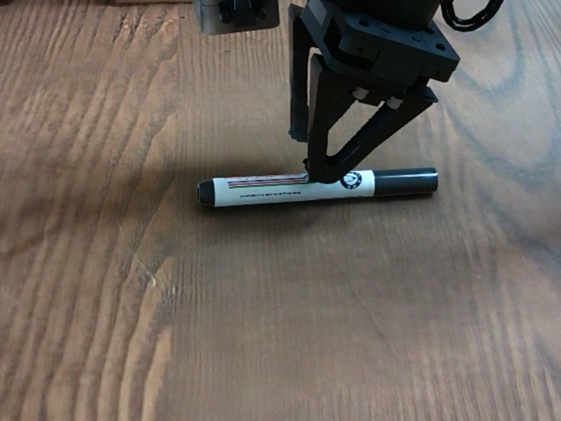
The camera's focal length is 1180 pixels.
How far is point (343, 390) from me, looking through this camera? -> 550 mm
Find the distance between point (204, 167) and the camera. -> 715 mm
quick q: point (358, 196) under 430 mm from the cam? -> no
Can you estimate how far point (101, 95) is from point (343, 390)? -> 327 mm
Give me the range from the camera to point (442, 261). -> 640 mm
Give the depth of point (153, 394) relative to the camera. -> 544 mm
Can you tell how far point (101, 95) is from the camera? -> 791 mm
